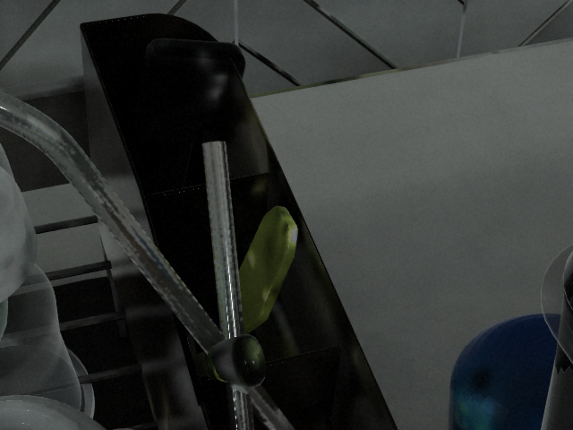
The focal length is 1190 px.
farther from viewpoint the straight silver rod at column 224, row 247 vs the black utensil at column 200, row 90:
black utensil
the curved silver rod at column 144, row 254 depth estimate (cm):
31
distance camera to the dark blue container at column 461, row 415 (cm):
39
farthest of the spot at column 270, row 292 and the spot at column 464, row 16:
spot at column 464, row 16
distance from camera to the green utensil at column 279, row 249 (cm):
39
